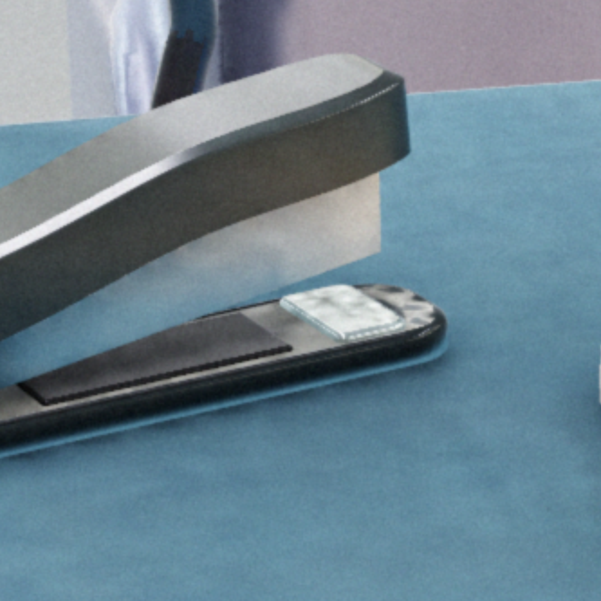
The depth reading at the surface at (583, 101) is 0.950 m.
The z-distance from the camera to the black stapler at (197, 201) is 0.765 m.
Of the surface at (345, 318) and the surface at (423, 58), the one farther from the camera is the surface at (423, 58).
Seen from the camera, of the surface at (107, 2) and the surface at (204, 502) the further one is the surface at (107, 2).
